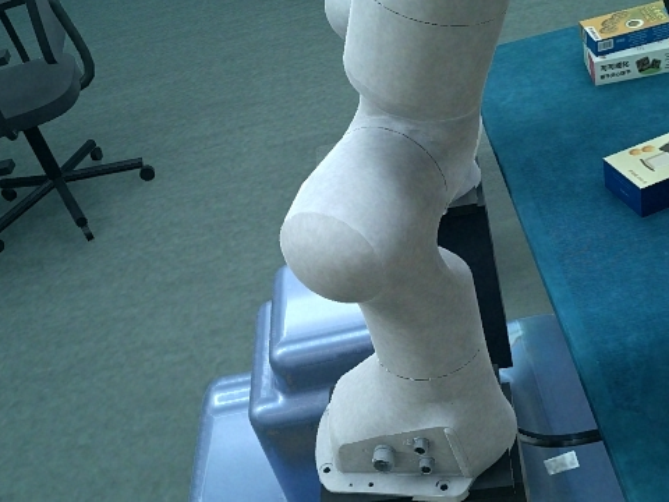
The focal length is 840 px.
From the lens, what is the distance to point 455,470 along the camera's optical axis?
33.80 inches

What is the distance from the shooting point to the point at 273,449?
1.132 meters

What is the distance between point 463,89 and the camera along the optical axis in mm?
598

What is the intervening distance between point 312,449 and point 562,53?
2.940 ft

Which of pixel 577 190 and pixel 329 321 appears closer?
pixel 329 321

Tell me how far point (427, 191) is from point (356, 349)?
0.421 meters

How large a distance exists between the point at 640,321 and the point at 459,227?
0.361 meters

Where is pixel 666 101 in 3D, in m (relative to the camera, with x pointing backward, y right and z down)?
(-1.349, 0.541, -0.244)

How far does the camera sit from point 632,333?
97.7 cm

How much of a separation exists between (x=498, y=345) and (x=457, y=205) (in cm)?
31.1

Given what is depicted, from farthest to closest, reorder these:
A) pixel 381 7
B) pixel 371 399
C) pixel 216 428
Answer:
1. pixel 216 428
2. pixel 371 399
3. pixel 381 7

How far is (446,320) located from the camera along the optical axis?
2.490 ft

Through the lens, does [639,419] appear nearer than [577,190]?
Yes

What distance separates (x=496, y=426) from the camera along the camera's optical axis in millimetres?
863

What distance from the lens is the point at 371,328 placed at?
2.596 feet

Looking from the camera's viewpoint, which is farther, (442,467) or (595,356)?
(595,356)

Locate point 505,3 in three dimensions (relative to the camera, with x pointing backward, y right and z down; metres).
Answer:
(-0.563, 0.115, -0.167)

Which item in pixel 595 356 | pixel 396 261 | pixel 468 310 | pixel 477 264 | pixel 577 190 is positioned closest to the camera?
pixel 396 261

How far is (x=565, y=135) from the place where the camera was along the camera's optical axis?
1343 millimetres

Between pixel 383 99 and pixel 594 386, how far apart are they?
0.490 meters

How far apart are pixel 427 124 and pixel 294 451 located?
600mm

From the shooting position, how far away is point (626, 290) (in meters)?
1.035

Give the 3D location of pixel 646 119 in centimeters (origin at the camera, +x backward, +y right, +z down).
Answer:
(-132.3, 49.7, -21.0)
